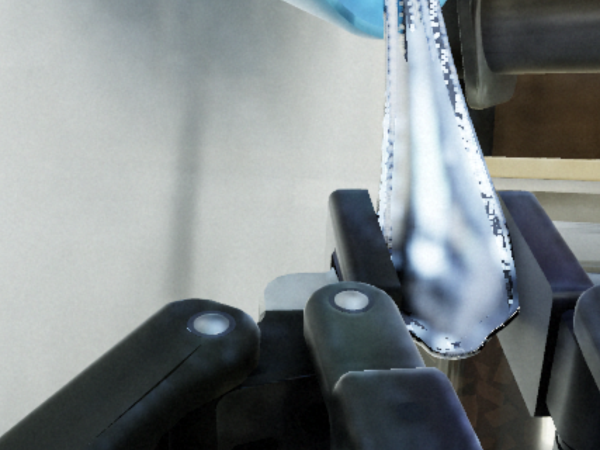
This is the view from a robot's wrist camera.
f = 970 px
does the point at (298, 106) sit closer to the lens than the silver spoon at (446, 173) does no
Need depth of the point at (322, 293) from the camera. Answer in millimetres. 126 millimetres
Which is closer to where the photo was taken from, the point at (304, 124) or the point at (271, 447)? the point at (271, 447)
Give the depth of the point at (55, 256) relative to the camera. Answer in millimetres. 224 millimetres
depth of the point at (471, 87)
Answer in millimetres. 400 millimetres
Compute the norm of the vector from the point at (471, 87) to the silver spoon at (446, 173). Answer in millimetres. 246 millimetres
Are the camera and the point at (167, 114) separated by more than 200 millimetres? yes
